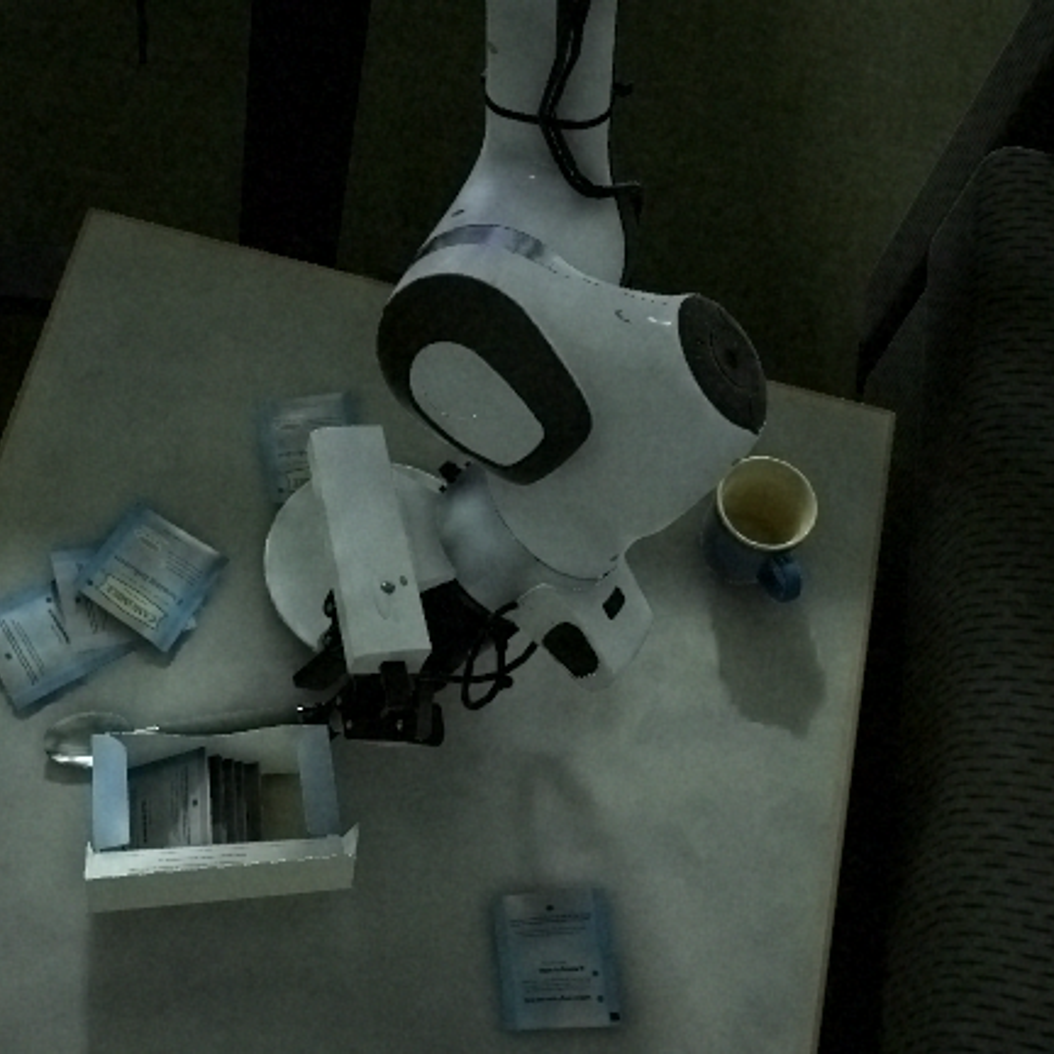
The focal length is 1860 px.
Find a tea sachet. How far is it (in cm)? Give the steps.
Position in the image: (157, 601)
Edges: (107, 541), (197, 606)
Apparent span = √((197 - 107)² + (606 - 541)²) = 111 px
Physical span ≈ 6.7 cm
Depth = focal length × physical span / apparent span = 1860 × 6.7 / 111 = 112.3 cm
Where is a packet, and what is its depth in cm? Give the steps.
Position in the image: (569, 964)
Edges: (548, 890), (563, 1026)
Apparent span = √((563 - 548)² + (1026 - 890)²) = 137 px
Physical span ≈ 7.5 cm
Depth = focal length × physical span / apparent span = 1860 × 7.5 / 137 = 101.8 cm
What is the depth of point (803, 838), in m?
1.103
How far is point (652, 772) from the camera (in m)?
1.111
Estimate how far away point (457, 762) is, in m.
1.100
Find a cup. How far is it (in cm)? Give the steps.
Position in the image: (760, 516)
Edges: (746, 582), (772, 459)
Apparent span = √((772 - 746)² + (582 - 459)²) = 126 px
Physical span ≈ 7.9 cm
Depth = focal length × physical span / apparent span = 1860 × 7.9 / 126 = 116.6 cm
